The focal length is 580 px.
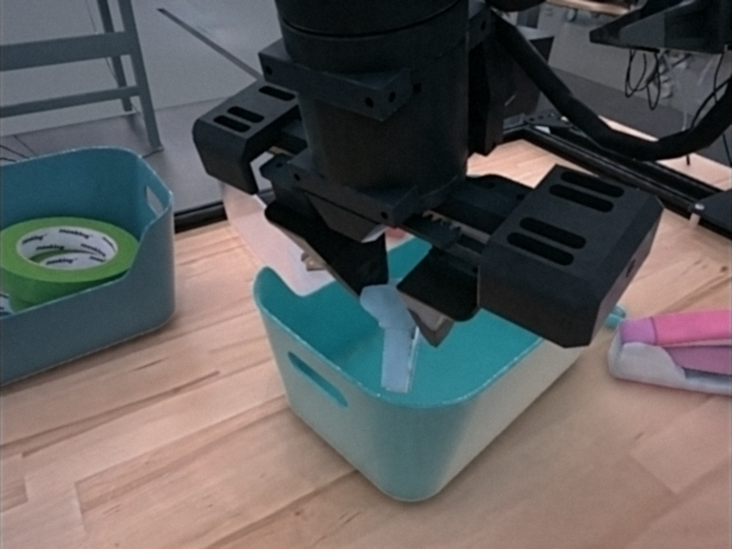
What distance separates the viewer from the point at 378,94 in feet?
0.503

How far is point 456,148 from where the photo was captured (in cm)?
18.9

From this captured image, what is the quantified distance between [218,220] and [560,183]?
0.568 m

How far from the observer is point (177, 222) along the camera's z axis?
2.202ft

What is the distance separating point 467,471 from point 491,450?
0.028 metres

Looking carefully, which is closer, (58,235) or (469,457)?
(469,457)

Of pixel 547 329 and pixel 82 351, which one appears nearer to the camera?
pixel 547 329

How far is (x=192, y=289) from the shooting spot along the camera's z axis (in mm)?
594

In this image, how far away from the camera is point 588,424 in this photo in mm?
458

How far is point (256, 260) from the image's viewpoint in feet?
2.092

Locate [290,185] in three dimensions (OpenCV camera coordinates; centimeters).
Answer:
(-3.0, -3.5, 22.5)

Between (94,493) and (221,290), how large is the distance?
23.8 centimetres

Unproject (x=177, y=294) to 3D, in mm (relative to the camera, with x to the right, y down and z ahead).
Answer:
(-192, 21, 586)

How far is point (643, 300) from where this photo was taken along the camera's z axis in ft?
1.928

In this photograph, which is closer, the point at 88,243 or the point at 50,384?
the point at 50,384

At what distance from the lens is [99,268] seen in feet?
1.682

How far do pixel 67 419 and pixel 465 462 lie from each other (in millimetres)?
311
